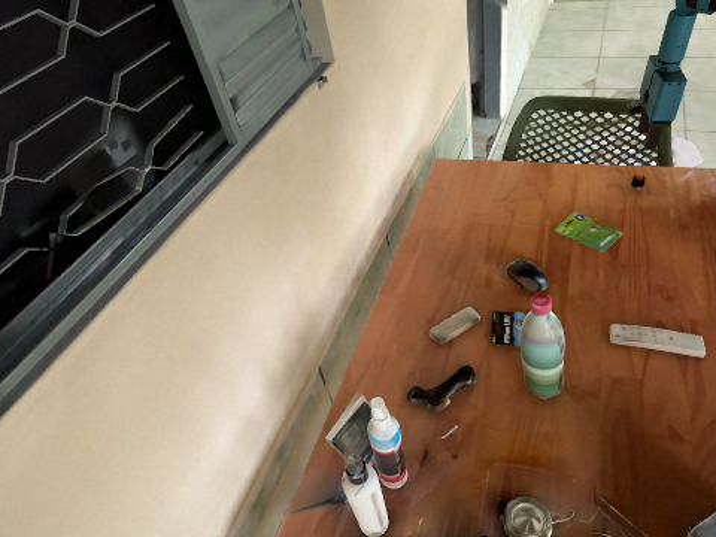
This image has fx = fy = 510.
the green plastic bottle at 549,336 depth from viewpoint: 782 mm
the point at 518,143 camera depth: 1551 mm
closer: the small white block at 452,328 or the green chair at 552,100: The small white block
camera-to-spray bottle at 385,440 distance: 704 mm
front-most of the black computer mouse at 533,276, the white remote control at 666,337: The white remote control
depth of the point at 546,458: 804 mm
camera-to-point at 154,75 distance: 777 mm
